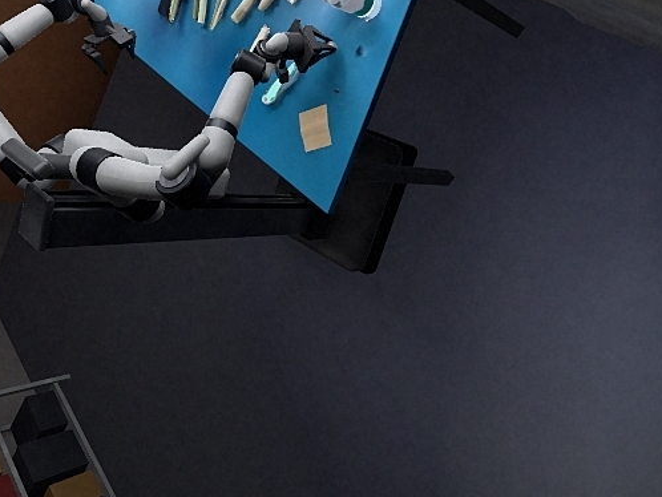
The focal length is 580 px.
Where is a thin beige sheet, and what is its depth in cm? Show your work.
Position in the image: (309, 130)
Endpoints: (312, 109), (317, 148)
Size in the image = √((317 - 312)² + (148 - 109)²) = 39 px
Real size ≈ 9.8 cm
Distance = focal length · real size / size in the image = 580 · 9.8 / 39 = 145.7 cm
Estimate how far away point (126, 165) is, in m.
1.137
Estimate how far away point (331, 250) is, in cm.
208.2
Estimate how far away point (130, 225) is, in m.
1.486
